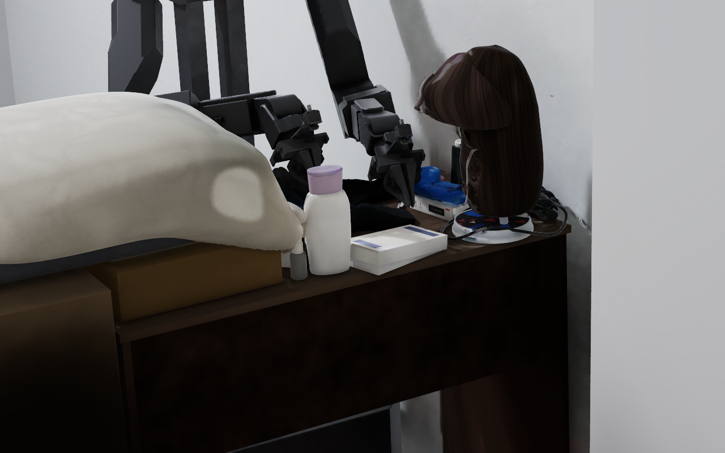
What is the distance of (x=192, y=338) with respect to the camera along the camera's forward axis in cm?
257.5

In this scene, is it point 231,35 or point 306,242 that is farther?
point 231,35

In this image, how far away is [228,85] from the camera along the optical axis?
130.89 inches

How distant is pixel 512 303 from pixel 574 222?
0.195m

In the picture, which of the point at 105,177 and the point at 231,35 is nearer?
the point at 105,177

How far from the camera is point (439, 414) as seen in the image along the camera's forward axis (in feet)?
11.392

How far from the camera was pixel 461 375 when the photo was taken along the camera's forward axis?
9.491ft

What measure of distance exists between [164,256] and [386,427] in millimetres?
1071

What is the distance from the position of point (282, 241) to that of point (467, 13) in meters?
0.788

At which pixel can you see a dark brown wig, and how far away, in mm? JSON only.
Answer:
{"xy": [462, 100], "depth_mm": 2632}

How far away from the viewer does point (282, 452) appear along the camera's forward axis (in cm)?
330.8

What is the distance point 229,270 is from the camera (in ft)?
8.370

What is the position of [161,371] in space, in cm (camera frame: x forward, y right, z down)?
(256.1, -34.1, 24.6)

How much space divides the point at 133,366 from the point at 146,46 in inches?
27.92

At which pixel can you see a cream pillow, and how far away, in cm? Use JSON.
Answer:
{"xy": [145, 180], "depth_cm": 234.1}

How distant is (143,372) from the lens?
2.544m

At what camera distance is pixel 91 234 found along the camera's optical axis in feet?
7.633

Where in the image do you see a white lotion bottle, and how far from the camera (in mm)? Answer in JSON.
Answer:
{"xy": [327, 238], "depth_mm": 2609}

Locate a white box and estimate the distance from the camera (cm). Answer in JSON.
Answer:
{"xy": [359, 264], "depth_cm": 265.4}

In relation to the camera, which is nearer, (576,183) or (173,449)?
(173,449)

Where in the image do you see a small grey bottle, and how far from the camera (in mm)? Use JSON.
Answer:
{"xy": [296, 273], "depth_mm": 2615}

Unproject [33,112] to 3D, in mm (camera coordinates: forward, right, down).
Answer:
(2542, -554, -192)
